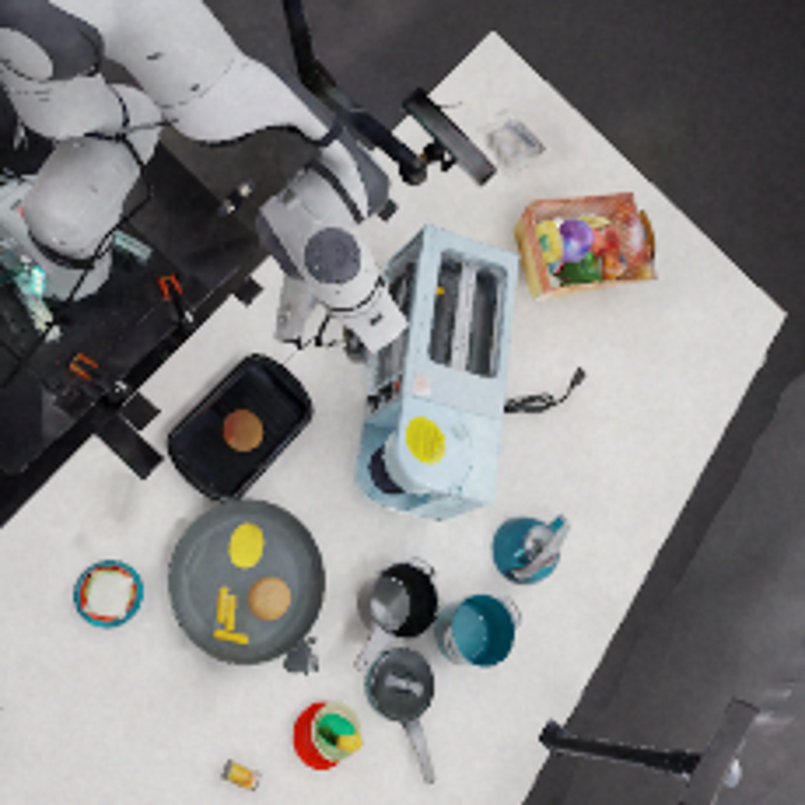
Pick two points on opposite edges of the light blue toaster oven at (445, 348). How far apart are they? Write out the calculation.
Real size ≈ 47.4 cm
Edges: (418, 517), (464, 238)
Size in the image = sqrt((464 - 418)^2 + (517 - 238)^2) = 283 px
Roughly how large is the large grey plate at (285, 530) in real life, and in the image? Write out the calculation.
Real size ≈ 25.2 cm
Edges: (246, 497), (246, 664)
Size in the image = 664 - 497 = 167 px
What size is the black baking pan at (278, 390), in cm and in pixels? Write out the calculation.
Real size ≈ 25.6 cm
Edges: (187, 482), (293, 376)
Size in the image = sqrt((293 - 187)^2 + (482 - 376)^2) = 150 px
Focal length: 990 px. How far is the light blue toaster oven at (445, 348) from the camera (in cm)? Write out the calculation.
Distance = focal length * real size / size in the image = 990 * 47.4 / 283 = 165.8 cm
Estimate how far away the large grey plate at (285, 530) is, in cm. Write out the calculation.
Distance = focal length * real size / size in the image = 990 * 25.2 / 167 = 149.4 cm
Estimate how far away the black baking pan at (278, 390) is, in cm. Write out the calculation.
Distance = focal length * real size / size in the image = 990 * 25.6 / 150 = 169.0 cm
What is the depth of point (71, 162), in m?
1.26
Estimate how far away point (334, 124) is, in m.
1.18
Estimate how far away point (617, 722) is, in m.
2.41
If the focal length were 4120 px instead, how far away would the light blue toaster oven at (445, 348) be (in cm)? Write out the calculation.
Distance = focal length * real size / size in the image = 4120 * 47.4 / 283 = 690.1 cm
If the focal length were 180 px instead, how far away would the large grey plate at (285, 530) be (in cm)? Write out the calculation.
Distance = focal length * real size / size in the image = 180 * 25.2 / 167 = 27.2 cm
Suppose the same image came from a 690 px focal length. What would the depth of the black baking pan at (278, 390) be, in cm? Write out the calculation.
Distance = focal length * real size / size in the image = 690 * 25.6 / 150 = 117.8 cm
